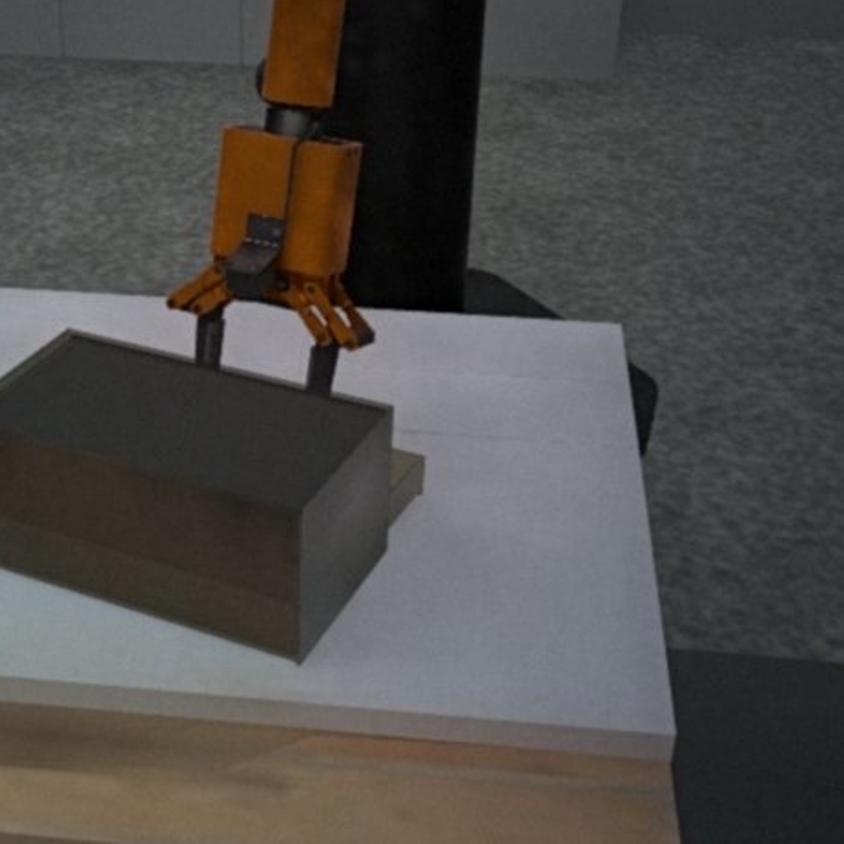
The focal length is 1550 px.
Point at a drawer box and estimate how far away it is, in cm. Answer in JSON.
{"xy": [221, 476], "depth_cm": 85.3}
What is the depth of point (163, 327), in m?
1.240
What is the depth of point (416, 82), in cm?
137.2
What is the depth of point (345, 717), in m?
0.845
